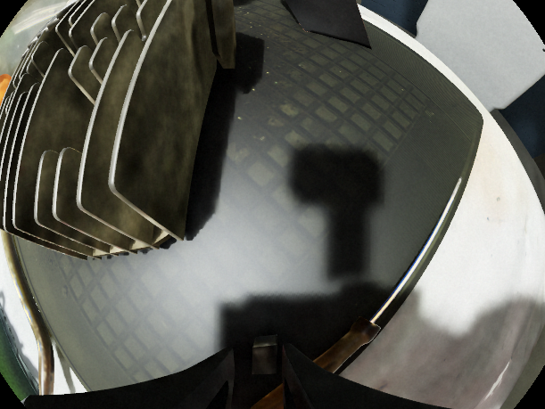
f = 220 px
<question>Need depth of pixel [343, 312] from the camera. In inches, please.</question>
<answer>Approx. 3.9 inches</answer>
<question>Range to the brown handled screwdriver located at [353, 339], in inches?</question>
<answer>Approx. 3.4 inches</answer>
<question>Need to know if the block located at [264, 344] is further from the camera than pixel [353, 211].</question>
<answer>No</answer>
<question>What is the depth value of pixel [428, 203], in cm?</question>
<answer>Approx. 11.3 centimeters</answer>
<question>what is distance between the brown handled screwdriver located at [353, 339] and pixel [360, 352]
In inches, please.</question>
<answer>Approx. 0.8 inches</answer>
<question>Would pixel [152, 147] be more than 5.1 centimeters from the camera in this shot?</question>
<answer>Yes</answer>
